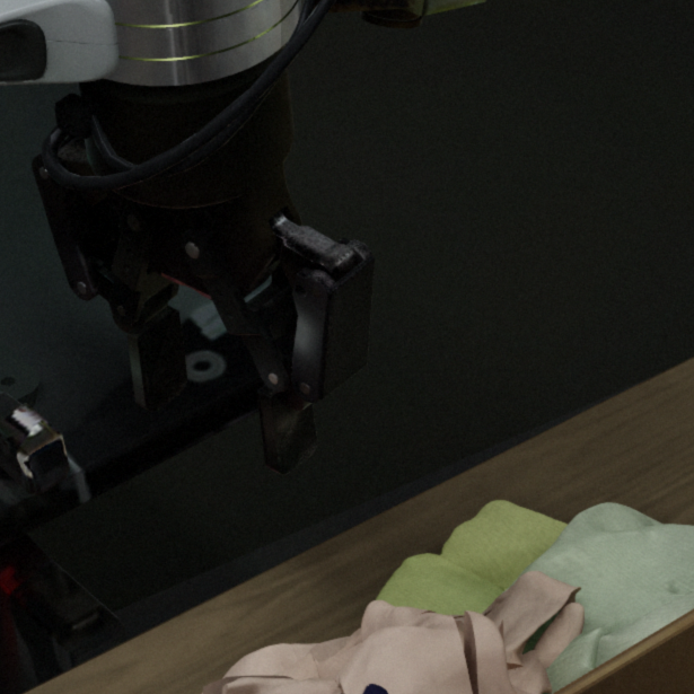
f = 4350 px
1. From where this photo was taken, how far away is the surface at (643, 314)? (in centimetres) Roughly is fine.
299
2. So how far away from us is the surface at (235, 588) in this picture? (in centimetres) Roughly is fine.
175
3. Give me the depth of the surface at (504, 437). (in centimetres) Roughly is fine.
289
4. What's the distance between the surface at (235, 588) and the surface at (643, 314)? (in centimetres) Roughly is fine.
127
5. How far would I have to move to get from the surface at (319, 253) to the surface at (249, 79) in a straight line? (in centimetres) Roughly is fine.
7
6. Which object lies further away from the lens, the surface at (249, 79) or the surface at (679, 325)?
surface at (679, 325)
7. distance from camera to the surface at (255, 504)? (in centimetres) Roughly is fine.
286
8. How far is the surface at (319, 253) from where the picture was taken? (in centimetres) Roughly is fine.
148
